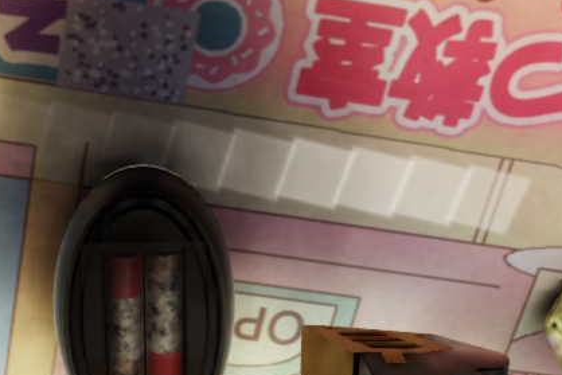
up/down move to align with the spot at pixel (175, 190) (tool frame) (mm; count up as positive) = 39
gripper-frame in-plane end effector move to the spot at pixel (145, 225) (mm; positive means right and up) = 1, 30
TCP lateral offset to the spot at pixel (61, 347) (mm; count right as positive) = -23
